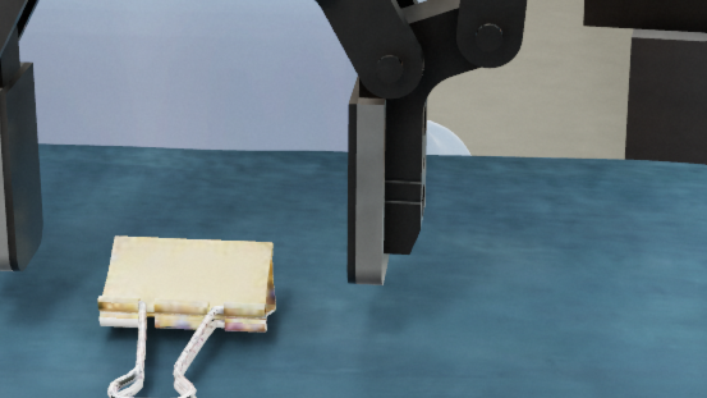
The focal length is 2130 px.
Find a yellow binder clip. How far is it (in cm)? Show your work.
Location: (219, 287)
Opposite edges: (101, 326), (265, 326)
Size in pixels = 265 - 101 = 164 px
True size ~ 3.2 cm
Distance = focal length * true size / size in pixels = 2130 * 3.2 / 164 = 41.6 cm
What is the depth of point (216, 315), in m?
0.411
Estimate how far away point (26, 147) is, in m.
0.418
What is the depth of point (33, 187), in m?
0.425
